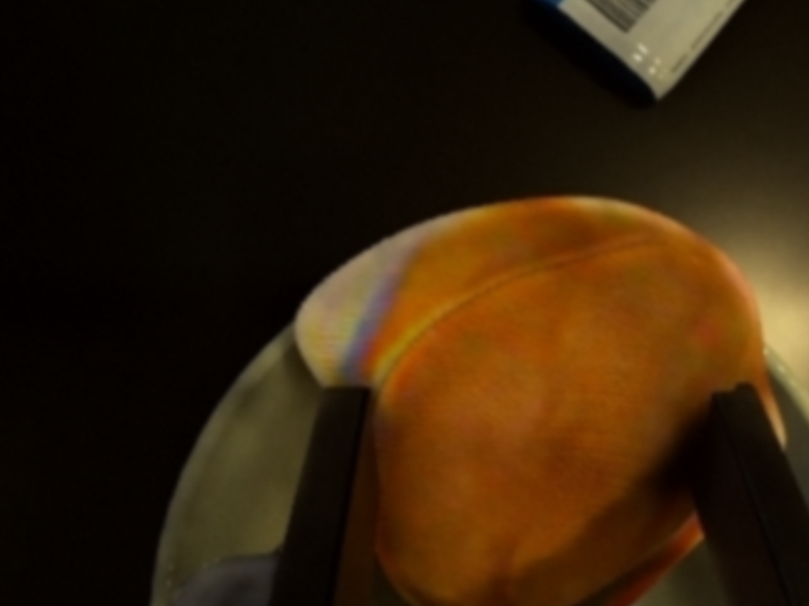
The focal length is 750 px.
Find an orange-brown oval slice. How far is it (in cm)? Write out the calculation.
Location: (515, 417)
Endpoints: (379, 484), (763, 339)
Span in pixels = √((763 - 379)² + (484 - 339)²) = 410 px
Actual span ≈ 6.1 cm
Depth = focal length · actual span / span in pixels = 750 · 6.1 / 410 = 11.2 cm
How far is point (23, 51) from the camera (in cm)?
19.3
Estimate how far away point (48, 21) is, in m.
0.194
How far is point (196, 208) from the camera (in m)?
0.189
